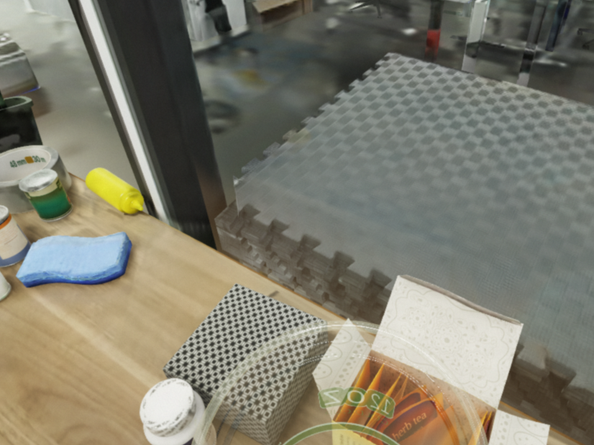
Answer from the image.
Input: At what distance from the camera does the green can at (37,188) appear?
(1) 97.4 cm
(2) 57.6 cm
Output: (2)
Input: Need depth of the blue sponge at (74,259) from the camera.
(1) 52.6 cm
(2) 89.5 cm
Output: (1)
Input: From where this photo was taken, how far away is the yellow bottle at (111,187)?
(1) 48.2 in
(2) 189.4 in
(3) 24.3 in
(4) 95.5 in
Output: (3)
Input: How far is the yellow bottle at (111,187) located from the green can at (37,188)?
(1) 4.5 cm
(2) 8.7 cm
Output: (2)
